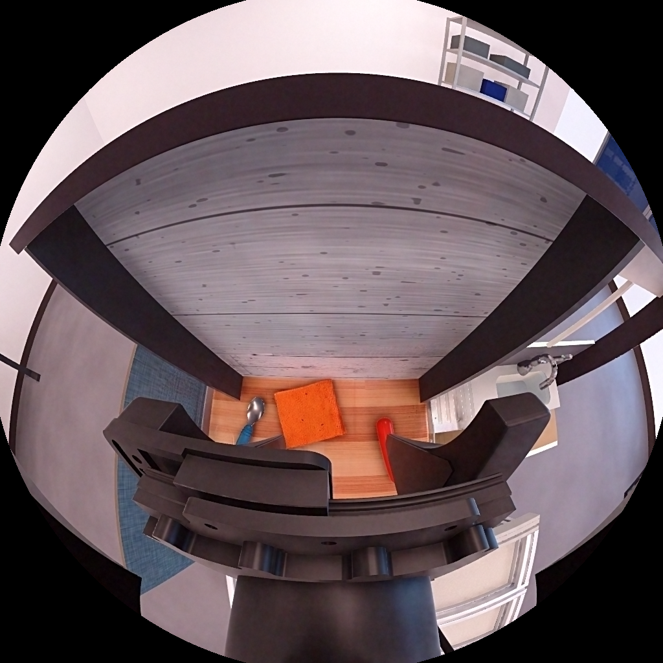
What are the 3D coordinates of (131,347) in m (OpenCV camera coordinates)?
(-1.140, 0.090, 1.000)

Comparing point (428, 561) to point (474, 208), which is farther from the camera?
point (474, 208)

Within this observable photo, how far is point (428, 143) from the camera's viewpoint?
0.229ft

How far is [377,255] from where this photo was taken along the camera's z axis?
0.446 ft

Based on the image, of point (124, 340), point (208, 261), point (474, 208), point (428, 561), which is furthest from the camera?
point (124, 340)

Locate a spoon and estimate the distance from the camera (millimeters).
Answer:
[255, 410], 381 millimeters

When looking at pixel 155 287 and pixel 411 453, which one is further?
pixel 155 287

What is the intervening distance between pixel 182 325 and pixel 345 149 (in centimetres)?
23.6

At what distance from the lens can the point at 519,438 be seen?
0.141ft

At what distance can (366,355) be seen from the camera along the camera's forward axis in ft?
0.962

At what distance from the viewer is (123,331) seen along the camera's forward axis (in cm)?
13.3

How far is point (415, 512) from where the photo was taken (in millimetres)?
27

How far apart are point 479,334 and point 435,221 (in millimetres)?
155

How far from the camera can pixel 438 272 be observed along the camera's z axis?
14.6 centimetres

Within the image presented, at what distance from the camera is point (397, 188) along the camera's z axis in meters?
0.093

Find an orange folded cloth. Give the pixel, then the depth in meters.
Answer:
(314, 407), 0.374 meters

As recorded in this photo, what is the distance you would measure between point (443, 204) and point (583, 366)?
24.39 inches

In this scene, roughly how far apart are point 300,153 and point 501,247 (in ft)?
0.422

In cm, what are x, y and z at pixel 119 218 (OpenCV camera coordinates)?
(-13.2, -7.1, 9.2)
